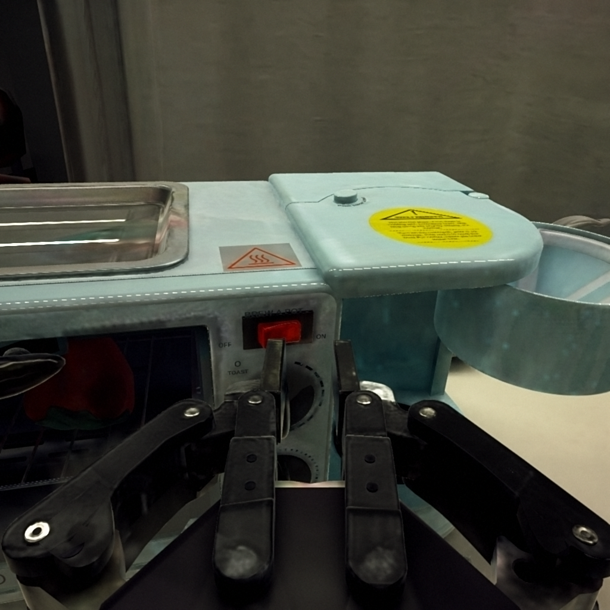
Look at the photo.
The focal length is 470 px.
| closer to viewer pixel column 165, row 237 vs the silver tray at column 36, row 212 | Pixel column 165, row 237 |
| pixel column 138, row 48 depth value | 99 cm |
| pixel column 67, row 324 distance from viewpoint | 18 cm |
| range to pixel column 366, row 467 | 11 cm |
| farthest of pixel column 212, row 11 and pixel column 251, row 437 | Pixel column 212, row 11 |
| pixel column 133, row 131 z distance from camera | 110 cm |
